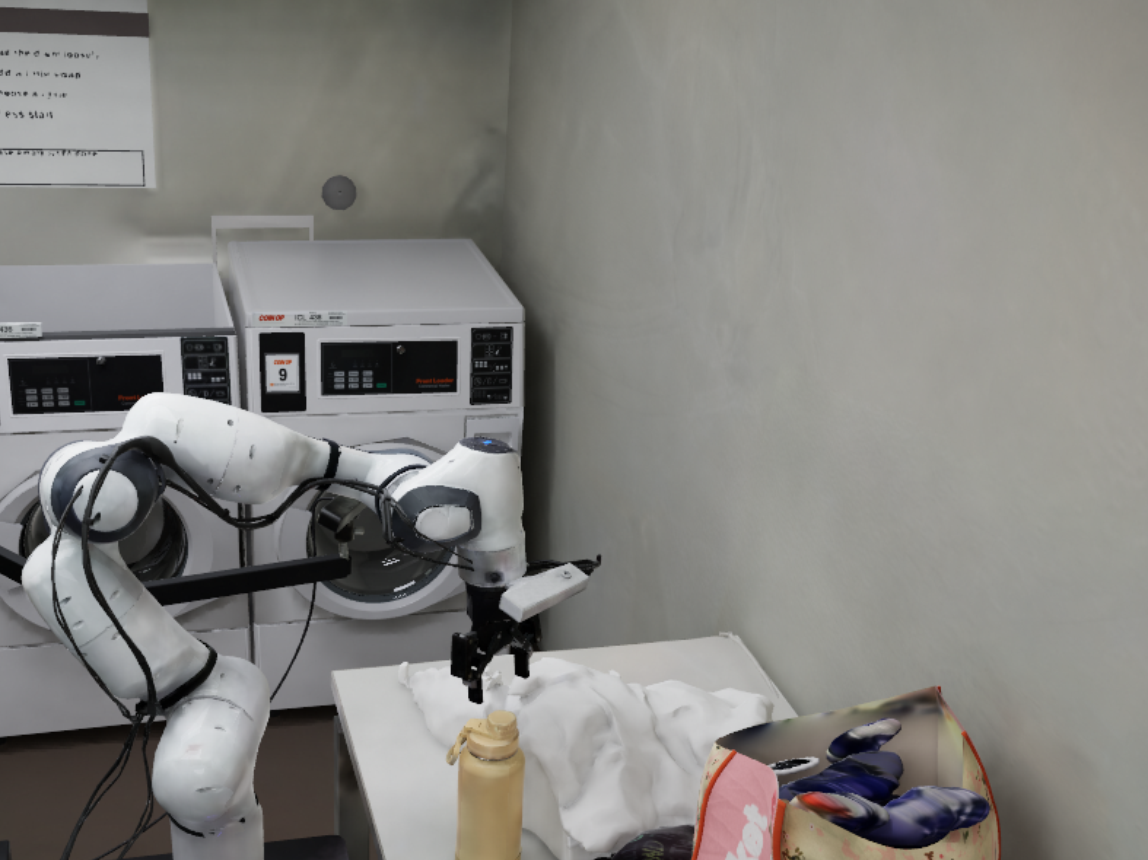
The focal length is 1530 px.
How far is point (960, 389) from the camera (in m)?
2.057
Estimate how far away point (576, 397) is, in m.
3.794
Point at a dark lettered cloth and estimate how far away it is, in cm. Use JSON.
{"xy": [676, 851], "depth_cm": 204.8}
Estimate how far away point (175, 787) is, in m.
1.721
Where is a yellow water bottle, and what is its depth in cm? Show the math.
Position in the image: (476, 822)
Edge pixels: (456, 811), (522, 811)
Span in the image = 522 - 456 = 66 px
Real span ~ 9.0 cm
Depth = focal length * real span / span in the image = 1530 * 9.0 / 66 = 208.6 cm
